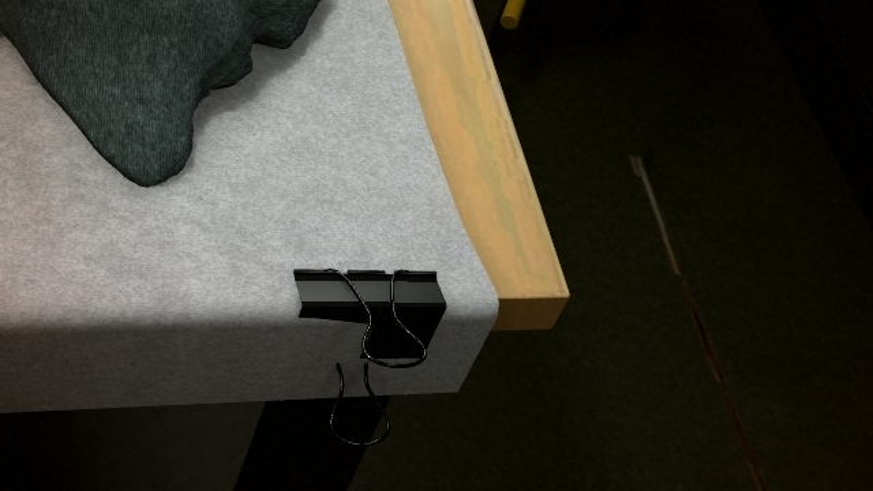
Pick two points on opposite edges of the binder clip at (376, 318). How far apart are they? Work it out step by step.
Actual size ≈ 6.9 cm
Endpoints: (298, 317), (440, 319)
Size in pixels = √((440 − 298)² + (319 − 317)²) = 142 px
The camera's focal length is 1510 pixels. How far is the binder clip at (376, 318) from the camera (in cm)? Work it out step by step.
Distance from the camera = focal length × actual size / size in pixels = 1510 × 6.9 / 142 = 73.4 cm
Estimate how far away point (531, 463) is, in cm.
159.9
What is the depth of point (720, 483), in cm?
165.7
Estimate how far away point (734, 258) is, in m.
1.897
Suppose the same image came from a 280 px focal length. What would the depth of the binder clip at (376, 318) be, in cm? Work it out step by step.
Distance from the camera = focal length × actual size / size in pixels = 280 × 6.9 / 142 = 13.6 cm
